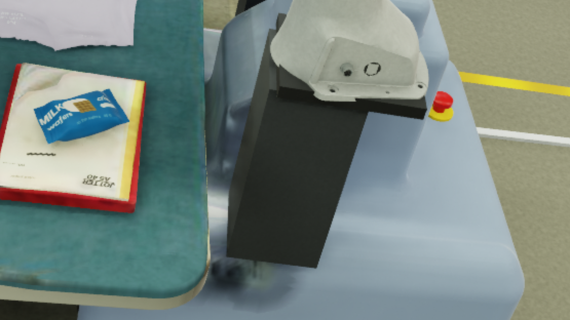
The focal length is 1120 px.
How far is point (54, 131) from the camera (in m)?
1.283
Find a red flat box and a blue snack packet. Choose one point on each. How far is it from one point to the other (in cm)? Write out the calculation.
Red flat box: pixel (39, 197), depth ≈ 123.7 cm
Blue snack packet: pixel (53, 123), depth ≈ 128.9 cm
Difference across the image ≈ 7.9 cm
Depth difference = 128.9 − 123.7 = 5.2 cm
Total distance = √(difference across the image² + depth difference²) = √(7.9² + 5.2²) = 9.5 cm
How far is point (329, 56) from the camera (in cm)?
147.6
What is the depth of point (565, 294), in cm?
233.0
